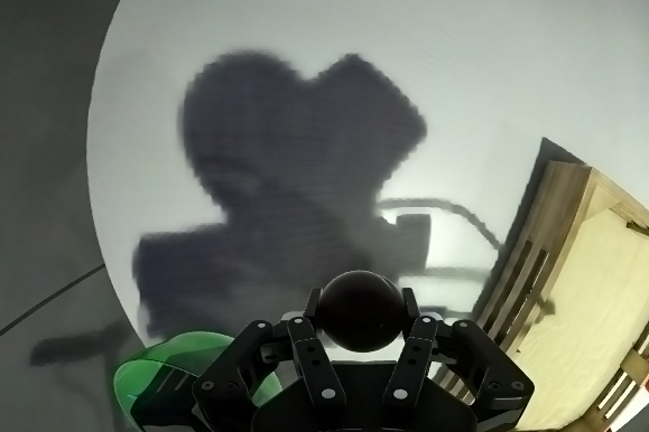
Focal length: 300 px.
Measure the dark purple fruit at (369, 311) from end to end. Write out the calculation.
True span ≈ 4.9 cm
Opposite edges: (319, 311), (404, 311)
Span in pixels = 404 − 319 = 85 px
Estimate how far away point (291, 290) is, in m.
0.221
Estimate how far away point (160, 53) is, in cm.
16.4
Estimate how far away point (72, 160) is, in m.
0.481
